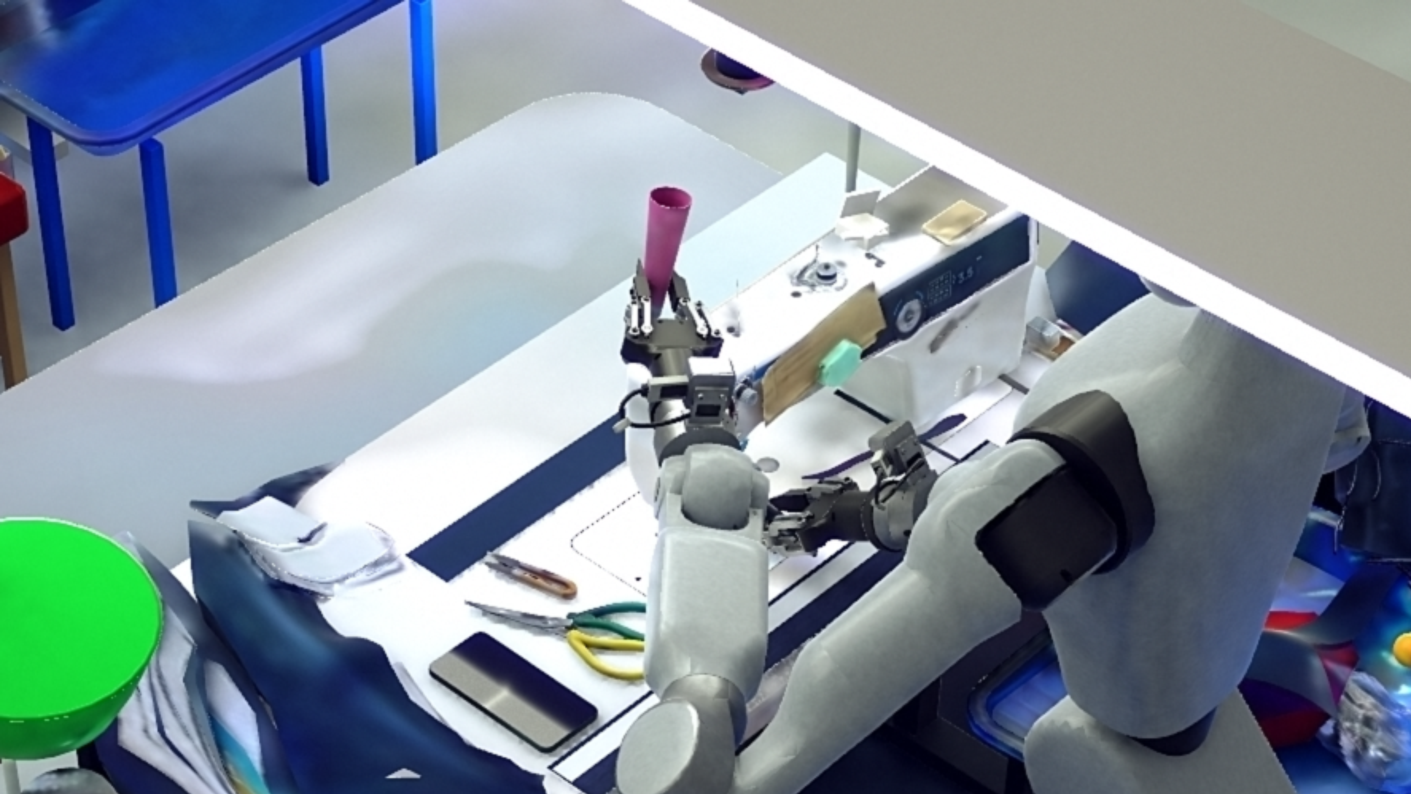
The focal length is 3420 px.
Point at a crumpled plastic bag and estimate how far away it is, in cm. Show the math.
Pixel: (1379, 748)
Opposite edges: (1353, 774), (1410, 709)
Size in pixels = √((1410 − 1353)² + (774 − 709)²) = 86 px
Physical size ≈ 9.2 cm
Depth = focal length × physical size ÷ size in pixels = 3420 × 9.2 ÷ 86 = 365.9 cm
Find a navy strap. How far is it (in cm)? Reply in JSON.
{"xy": [548, 489], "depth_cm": 345.2}
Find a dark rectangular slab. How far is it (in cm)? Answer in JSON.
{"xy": [463, 667], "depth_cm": 324.4}
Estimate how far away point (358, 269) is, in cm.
376.0
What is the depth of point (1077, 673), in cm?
295.7
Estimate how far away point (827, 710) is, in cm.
269.3
